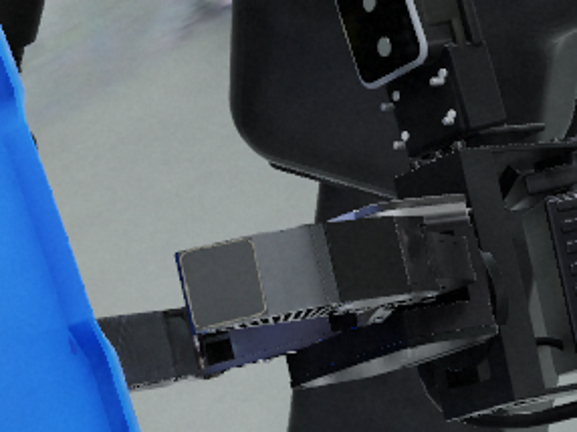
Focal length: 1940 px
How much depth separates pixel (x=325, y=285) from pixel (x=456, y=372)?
0.14 meters

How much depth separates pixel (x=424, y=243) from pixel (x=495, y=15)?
0.32 meters

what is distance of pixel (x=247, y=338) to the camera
0.71 meters

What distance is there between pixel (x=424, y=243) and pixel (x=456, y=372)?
0.11 meters

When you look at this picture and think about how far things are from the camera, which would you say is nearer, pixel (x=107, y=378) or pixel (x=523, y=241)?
pixel (x=107, y=378)

